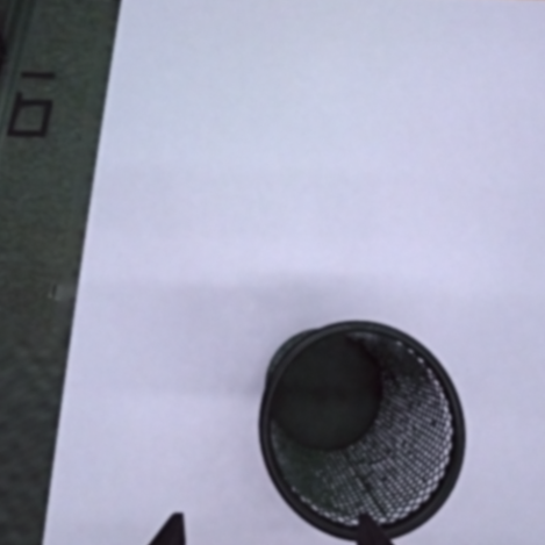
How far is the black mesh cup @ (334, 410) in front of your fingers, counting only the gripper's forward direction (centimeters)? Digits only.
12.7
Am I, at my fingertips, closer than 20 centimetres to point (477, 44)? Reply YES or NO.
NO
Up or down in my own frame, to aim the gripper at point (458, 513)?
down
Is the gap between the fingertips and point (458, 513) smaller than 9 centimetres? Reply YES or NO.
NO
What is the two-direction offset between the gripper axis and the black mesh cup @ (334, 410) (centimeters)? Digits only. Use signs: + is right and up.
(+4.5, -5.4)
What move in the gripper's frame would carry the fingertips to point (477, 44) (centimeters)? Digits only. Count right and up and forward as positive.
(+18.1, +22.1, +25.2)
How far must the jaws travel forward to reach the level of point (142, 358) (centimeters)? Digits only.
13.9
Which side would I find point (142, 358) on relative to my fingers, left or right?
left
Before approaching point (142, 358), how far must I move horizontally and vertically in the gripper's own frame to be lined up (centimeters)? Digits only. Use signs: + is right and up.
(-9.2, -2.1)
